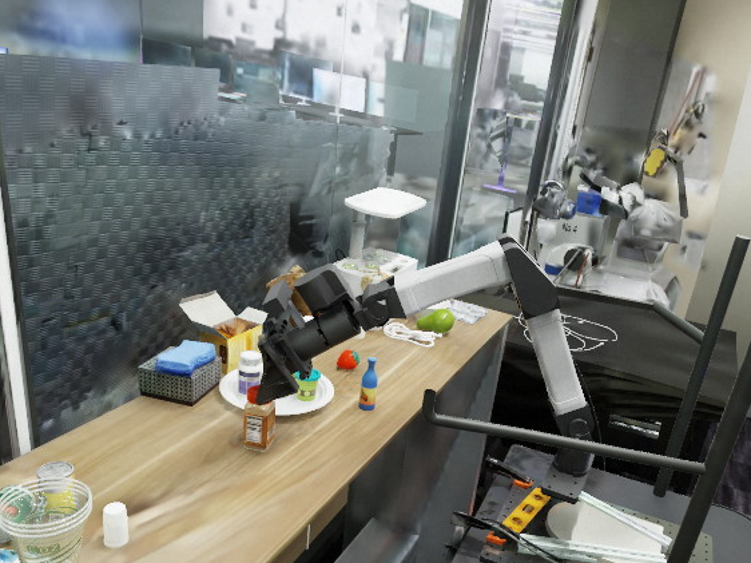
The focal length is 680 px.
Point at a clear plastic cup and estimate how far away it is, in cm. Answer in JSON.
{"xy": [51, 552], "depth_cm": 79.1}
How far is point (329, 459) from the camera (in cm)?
119.2
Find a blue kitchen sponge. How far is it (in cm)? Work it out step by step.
Position in the image: (197, 357)
Edge pixels: (159, 355), (210, 361)
Size in pixels = sqrt((210 - 159)**2 + (361 - 355)**2) = 51 px
Actual size ~ 9.0 cm
Distance from the camera = focal length * actual size / size in pixels = 680 * 9.0 / 51 = 120.0 cm
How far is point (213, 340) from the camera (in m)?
1.388
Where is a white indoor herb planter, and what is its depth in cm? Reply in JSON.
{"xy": [364, 202], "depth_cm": 164.7}
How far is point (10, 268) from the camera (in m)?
0.978
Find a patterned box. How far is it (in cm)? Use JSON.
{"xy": [190, 385], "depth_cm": 125.1}
